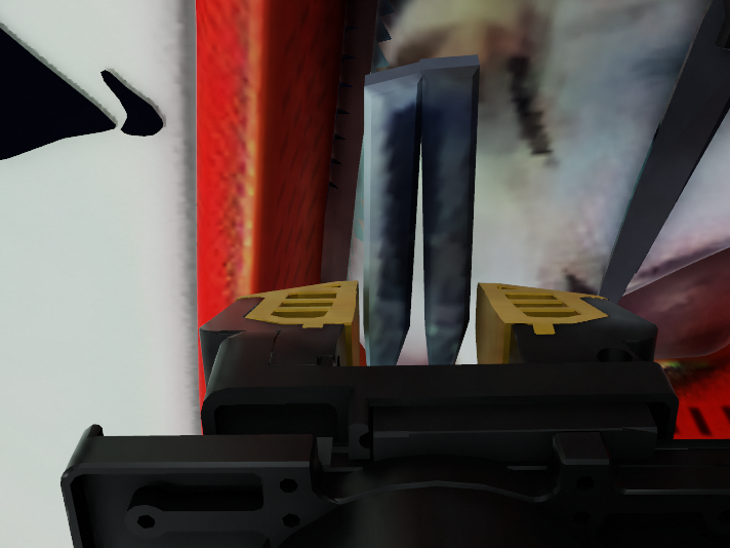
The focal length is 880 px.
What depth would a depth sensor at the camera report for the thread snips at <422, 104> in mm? 185
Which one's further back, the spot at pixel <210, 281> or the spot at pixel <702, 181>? spot at pixel <702, 181>
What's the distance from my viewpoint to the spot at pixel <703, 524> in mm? 128
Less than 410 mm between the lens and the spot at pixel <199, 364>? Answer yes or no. yes
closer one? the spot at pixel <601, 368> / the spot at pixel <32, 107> spot at pixel <601, 368>
